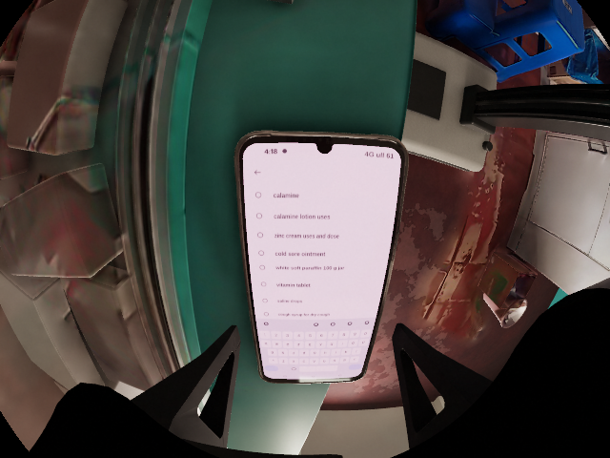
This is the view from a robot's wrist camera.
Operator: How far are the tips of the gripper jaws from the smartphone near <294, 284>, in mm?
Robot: Approx. 33 mm
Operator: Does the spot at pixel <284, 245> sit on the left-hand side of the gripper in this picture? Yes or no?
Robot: Yes
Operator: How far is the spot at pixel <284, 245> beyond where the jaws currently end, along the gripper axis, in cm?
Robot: Approx. 1.0 cm
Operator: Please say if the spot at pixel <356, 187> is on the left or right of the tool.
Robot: Right
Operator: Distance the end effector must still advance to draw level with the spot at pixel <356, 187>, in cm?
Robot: Approx. 1.3 cm
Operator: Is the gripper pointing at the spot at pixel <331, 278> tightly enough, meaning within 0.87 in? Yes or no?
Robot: No
